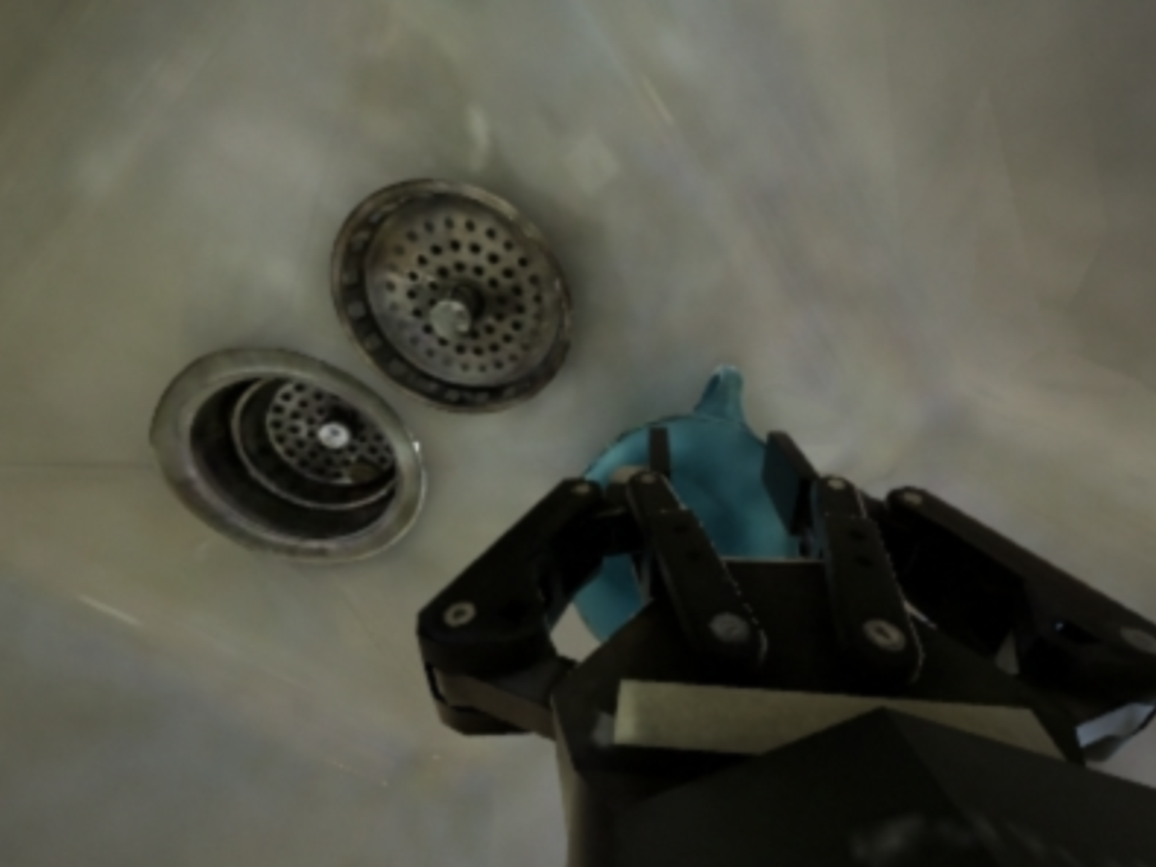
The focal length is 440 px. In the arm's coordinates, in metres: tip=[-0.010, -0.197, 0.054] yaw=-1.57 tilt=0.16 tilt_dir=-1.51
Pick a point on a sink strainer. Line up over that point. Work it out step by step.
Sink strainer: pixel (469, 288)
Where the gripper would land: (703, 433)
Offset right in the image ≈ -0.092 m
Offset up in the image ≈ 0.057 m
Image right, in the arm's axes = (cos(yaw), sin(yaw)) = (cos(-1.57), sin(-1.57)) = (0.001, -1.000)
Image up, in the arm's axes = (-sin(yaw), cos(yaw)) = (1.000, 0.001)
Move = offset right · image right + offset up · image up = -0.092 · (0.001, -1.000) + 0.057 · (1.000, 0.001) = (0.057, 0.092) m
New position = tip + move = (-0.010, -0.197) + (0.057, 0.092) = (0.047, -0.105) m
Distance to move = √(0.057² + 0.092²) = 0.108 m
Lined up already (within 0.02 m)? 0.108 ≥ 0.02, so no
